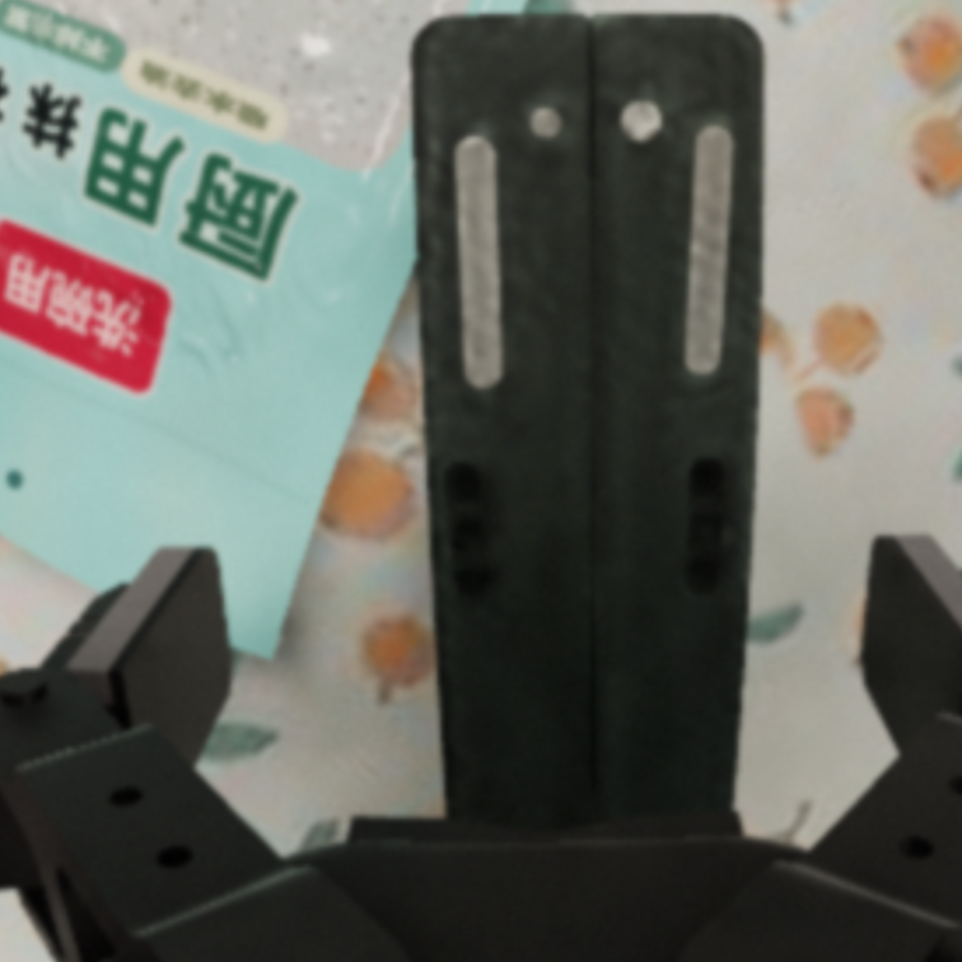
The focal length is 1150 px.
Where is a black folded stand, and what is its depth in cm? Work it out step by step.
Position in the image: (529, 211)
Opposite edges: (423, 423), (758, 423)
Span in the image = 758 − 423 = 335 px
Physical span ≈ 6.1 cm
Depth = focal length × physical span / span in the image = 1150 × 6.1 / 335 = 20.9 cm
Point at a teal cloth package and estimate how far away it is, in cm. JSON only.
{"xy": [197, 15], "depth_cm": 25.4}
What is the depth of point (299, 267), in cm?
28.1
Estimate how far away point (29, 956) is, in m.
0.357
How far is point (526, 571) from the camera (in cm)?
21.3
